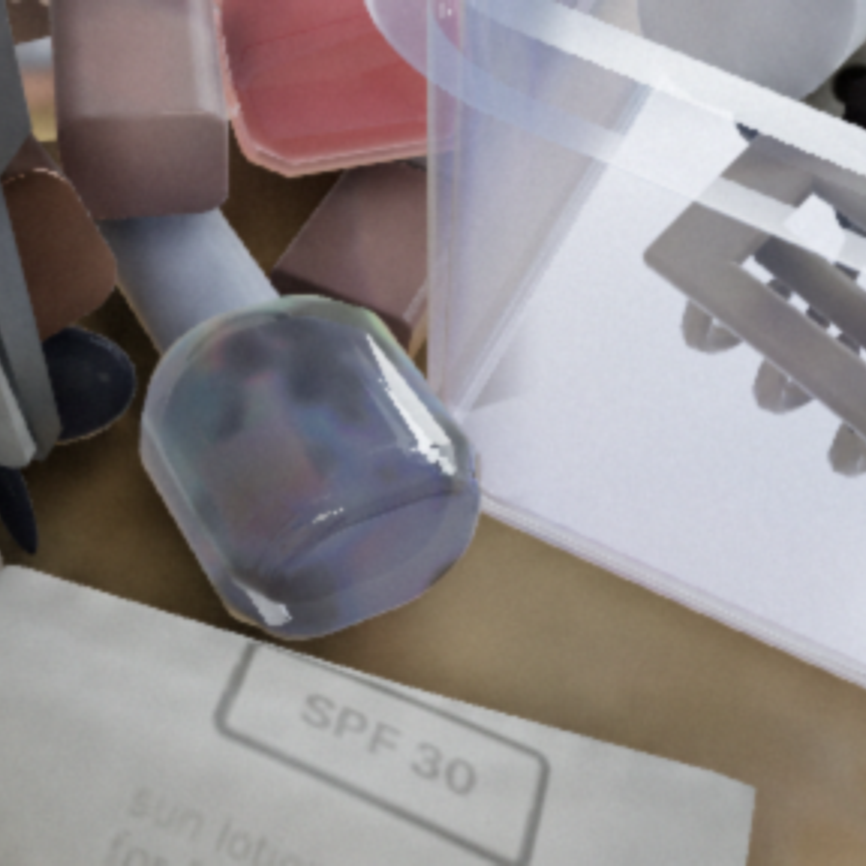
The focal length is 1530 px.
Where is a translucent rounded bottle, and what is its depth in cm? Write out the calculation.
Position in the image: (305, 443)
Endpoints: (226, 313), (396, 606)
Size in pixels = √((396 - 226)² + (606 - 313)²) = 339 px
Actual size ≈ 3.8 cm
Depth = focal length · actual size / size in pixels = 1530 · 3.8 / 339 = 17.2 cm
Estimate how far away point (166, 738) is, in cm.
14.2
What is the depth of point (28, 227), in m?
0.159
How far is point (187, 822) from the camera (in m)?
0.138
